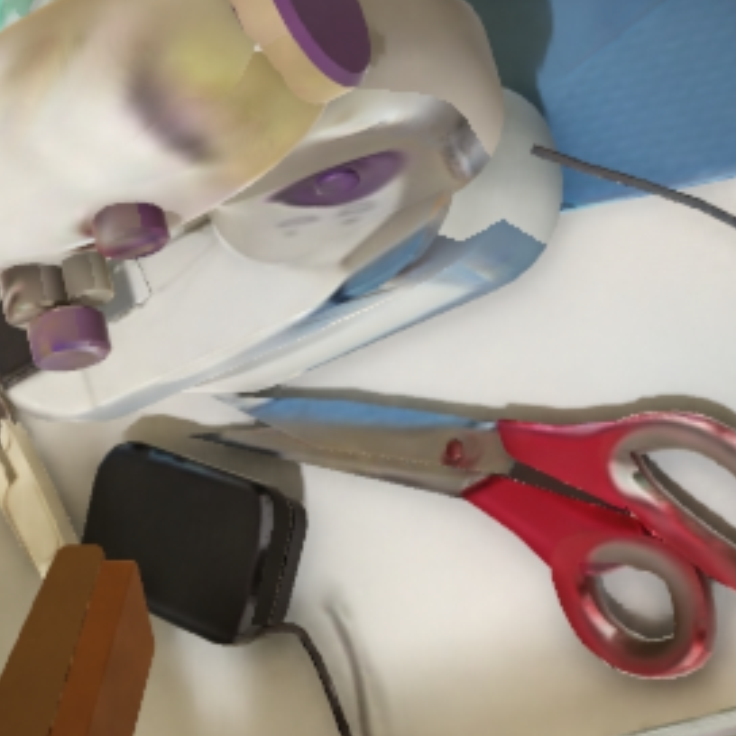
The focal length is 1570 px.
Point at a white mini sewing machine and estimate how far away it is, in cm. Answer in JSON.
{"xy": [244, 236], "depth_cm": 50.2}
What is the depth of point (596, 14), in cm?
55.6
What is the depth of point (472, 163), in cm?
47.9
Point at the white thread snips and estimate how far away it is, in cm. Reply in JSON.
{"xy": [31, 507], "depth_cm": 62.4}
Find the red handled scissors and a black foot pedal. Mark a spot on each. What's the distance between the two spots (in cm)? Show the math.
Red handled scissors: pixel (372, 439), depth ≈ 56.3 cm
Black foot pedal: pixel (231, 526), depth ≈ 56.2 cm
Gap across the image ≈ 5.9 cm
Depth gap = 56.3 − 56.2 = 0.1 cm
Straight-line distance = √(gap across the image² + depth gap²) = √(5.9² + 0.1²) = 5.9 cm
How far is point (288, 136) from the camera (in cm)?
40.8
